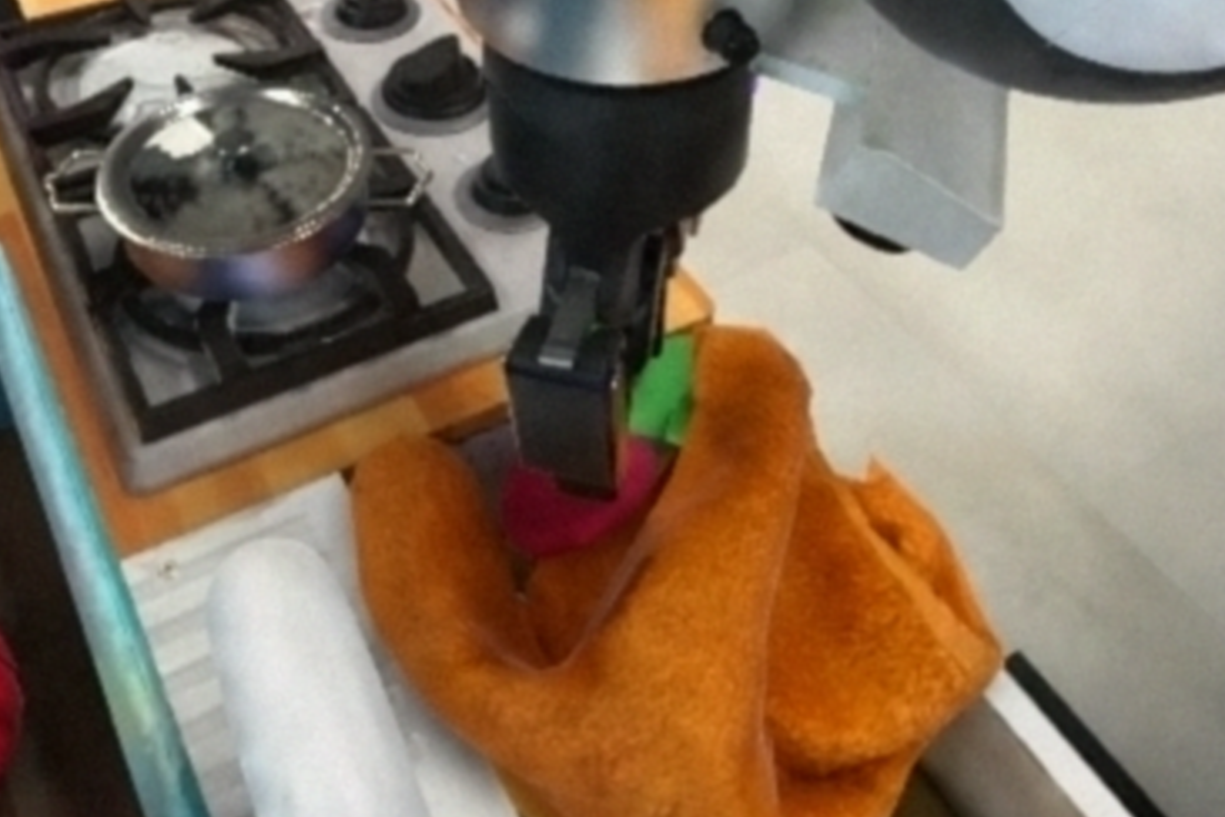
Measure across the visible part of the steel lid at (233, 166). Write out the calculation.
Actual span ≈ 9.8 cm
Edge pixels: (97, 189), (371, 143)
Span in pixels = √((371 − 97)² + (189 − 143)²) = 278 px
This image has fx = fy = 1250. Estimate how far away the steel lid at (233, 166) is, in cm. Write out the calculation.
Distance = focal length × actual span / span in pixels = 1250 × 9.8 / 278 = 44.1 cm
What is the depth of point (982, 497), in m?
1.15
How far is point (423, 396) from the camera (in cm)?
47.4
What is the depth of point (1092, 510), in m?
1.14
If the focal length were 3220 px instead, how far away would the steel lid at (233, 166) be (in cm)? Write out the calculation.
Distance = focal length × actual span / span in pixels = 3220 × 9.8 / 278 = 113.5 cm
